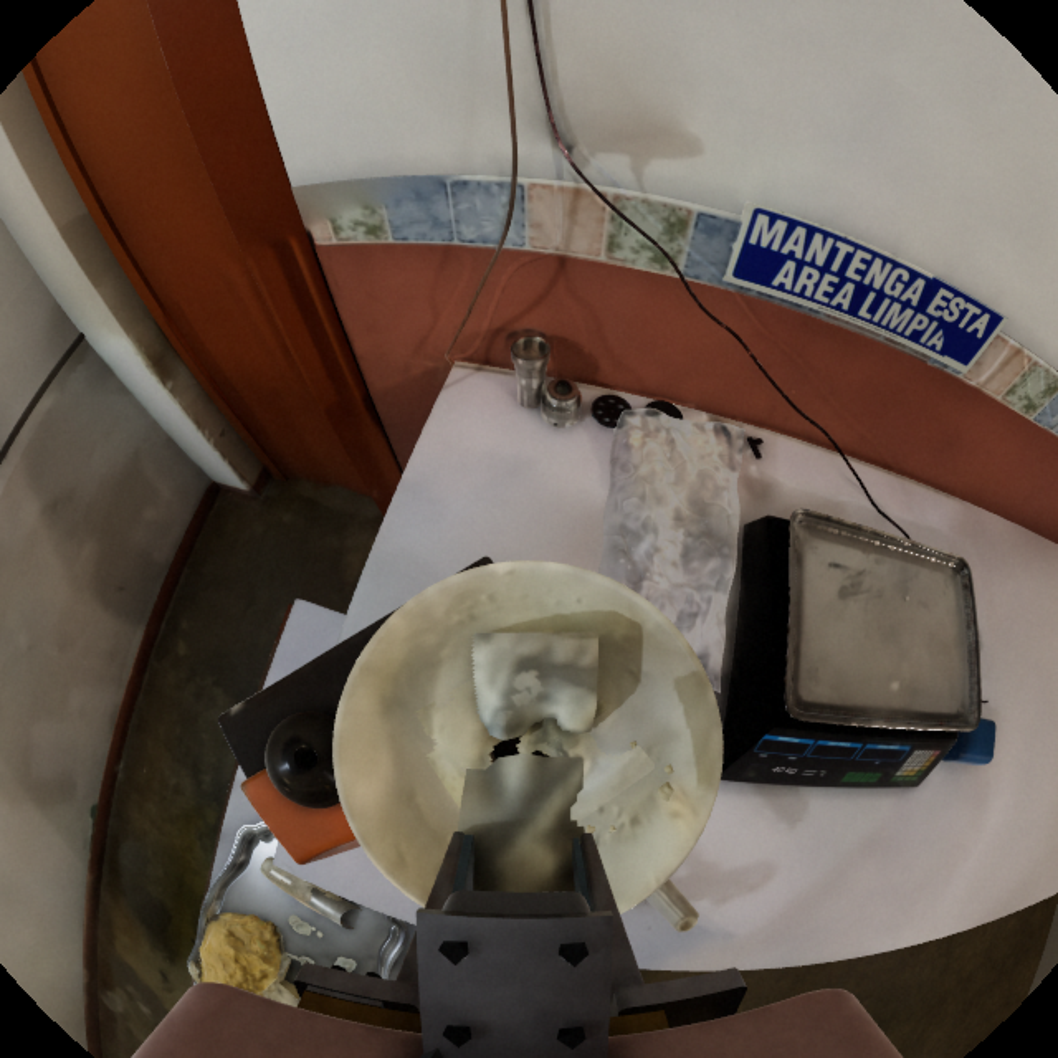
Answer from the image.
[request] Which is nearer to us in this shot, the short steel cylinder fitting at (554,397) or the steel scale pan at (908,600)?
[reply] the steel scale pan
[request] What does the short steel cylinder fitting at (554,397) measure across? Round it.
[reply] 6 cm
[request] Measure the straight-line distance from the short steel cylinder fitting at (554,397) to the steel scale pan at (908,600). Round it.
[reply] 55 cm
